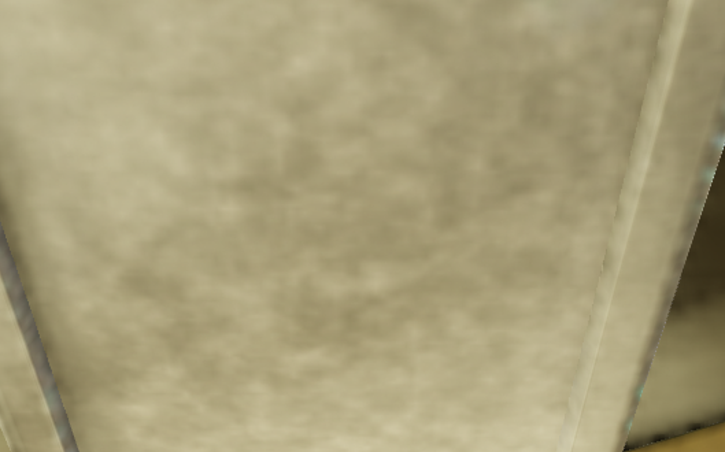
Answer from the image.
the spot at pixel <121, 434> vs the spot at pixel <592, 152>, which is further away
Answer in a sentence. Of the spot at pixel <121, 434> and the spot at pixel <592, 152>, the camera is farther from the spot at pixel <121, 434>.
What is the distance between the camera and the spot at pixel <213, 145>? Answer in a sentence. The estimated depth of the spot at pixel <213, 145> from the camera is 0.063 meters.
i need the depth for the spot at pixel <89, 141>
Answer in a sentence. In camera coordinates, the spot at pixel <89, 141> has a depth of 0.063 meters.
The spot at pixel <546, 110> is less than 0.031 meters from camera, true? No.
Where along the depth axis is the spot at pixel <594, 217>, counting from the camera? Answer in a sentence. The spot at pixel <594, 217> appears at a camera distance of 0.068 meters.
